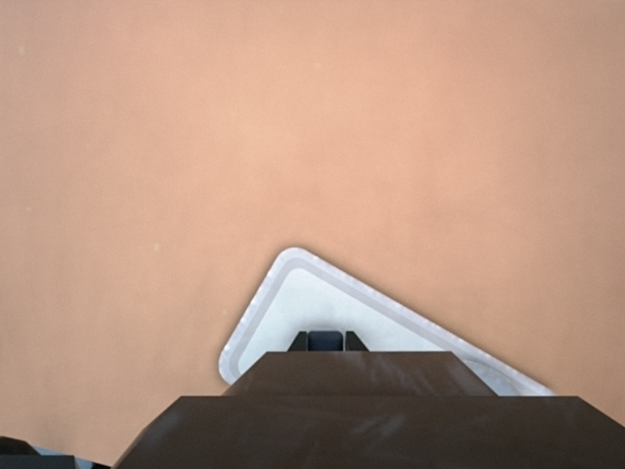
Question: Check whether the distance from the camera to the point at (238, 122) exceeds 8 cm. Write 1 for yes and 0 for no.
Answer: 1

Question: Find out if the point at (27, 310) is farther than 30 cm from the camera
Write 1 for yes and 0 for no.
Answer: 0

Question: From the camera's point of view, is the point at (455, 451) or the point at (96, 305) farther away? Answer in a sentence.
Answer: As for the point at (96, 305) and the point at (455, 451), the farther away is the point at (96, 305).

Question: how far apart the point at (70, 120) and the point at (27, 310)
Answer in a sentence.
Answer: Taking depth into account, the point at (70, 120) and the point at (27, 310) are 11.9 cm apart.

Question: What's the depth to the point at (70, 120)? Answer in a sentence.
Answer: The point at (70, 120) is at a depth of 18.6 cm.

